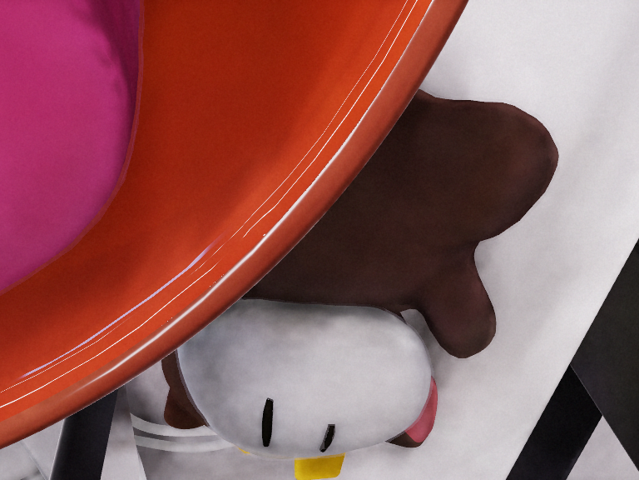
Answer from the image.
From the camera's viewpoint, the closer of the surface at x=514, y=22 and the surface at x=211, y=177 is the surface at x=211, y=177.
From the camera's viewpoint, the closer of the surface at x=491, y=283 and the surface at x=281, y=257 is the surface at x=281, y=257.
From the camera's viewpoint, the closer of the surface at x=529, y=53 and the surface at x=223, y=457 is the surface at x=529, y=53.
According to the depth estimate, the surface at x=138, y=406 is 18 centimeters from the camera.
